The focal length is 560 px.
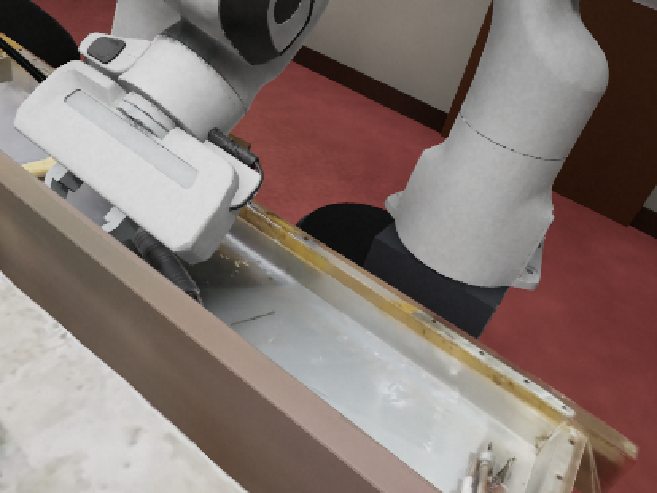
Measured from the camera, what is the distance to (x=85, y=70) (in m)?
0.433

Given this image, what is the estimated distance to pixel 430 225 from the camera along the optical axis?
21.98 inches

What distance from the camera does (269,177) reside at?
2.038 m

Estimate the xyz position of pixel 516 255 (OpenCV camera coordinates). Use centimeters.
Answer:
(18.6, 0.8, 55.3)

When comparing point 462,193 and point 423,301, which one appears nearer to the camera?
point 462,193

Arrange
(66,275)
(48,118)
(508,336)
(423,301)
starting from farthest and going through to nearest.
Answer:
(508,336), (423,301), (48,118), (66,275)

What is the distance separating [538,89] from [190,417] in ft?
1.203

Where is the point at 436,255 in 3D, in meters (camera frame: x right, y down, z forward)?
(0.108, 0.008, 0.557)

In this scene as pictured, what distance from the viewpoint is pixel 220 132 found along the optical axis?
41.9 cm

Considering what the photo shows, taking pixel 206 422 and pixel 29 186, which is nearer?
pixel 206 422

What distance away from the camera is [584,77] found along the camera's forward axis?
452mm

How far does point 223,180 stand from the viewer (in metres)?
0.388

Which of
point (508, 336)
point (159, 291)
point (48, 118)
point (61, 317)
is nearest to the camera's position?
point (159, 291)

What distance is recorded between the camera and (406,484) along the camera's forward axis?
0.232 meters

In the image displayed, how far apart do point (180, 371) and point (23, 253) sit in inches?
5.44

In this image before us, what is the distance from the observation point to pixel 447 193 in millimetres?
540

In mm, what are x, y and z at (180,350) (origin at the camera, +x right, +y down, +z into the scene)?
(-72, 51, 278)

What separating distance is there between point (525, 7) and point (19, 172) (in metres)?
0.387

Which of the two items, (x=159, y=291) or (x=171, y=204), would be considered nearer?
(x=159, y=291)

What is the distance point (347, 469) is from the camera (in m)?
0.236

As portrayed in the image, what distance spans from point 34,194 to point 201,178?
10.8 centimetres

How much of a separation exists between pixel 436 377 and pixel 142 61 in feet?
1.220

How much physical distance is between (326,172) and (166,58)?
5.766 ft
